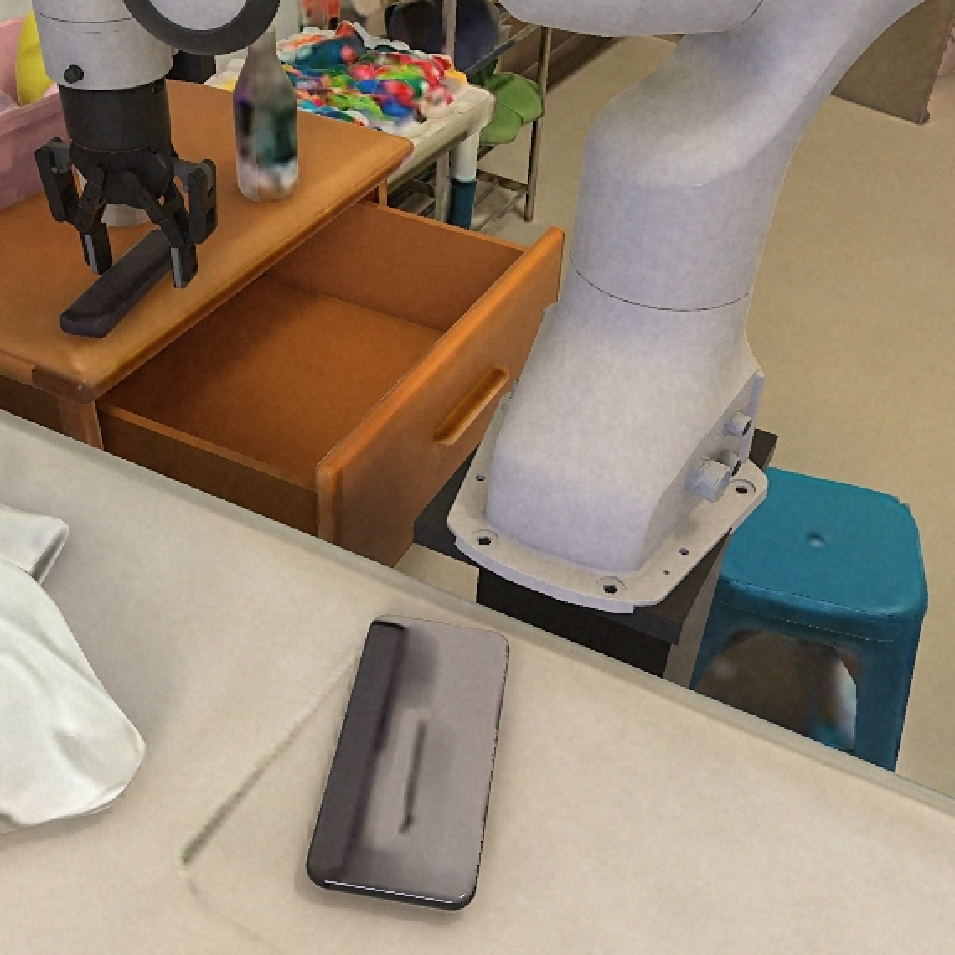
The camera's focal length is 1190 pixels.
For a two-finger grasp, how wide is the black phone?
3.0 inches

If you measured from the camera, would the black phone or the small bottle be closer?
The black phone, by the look of it.

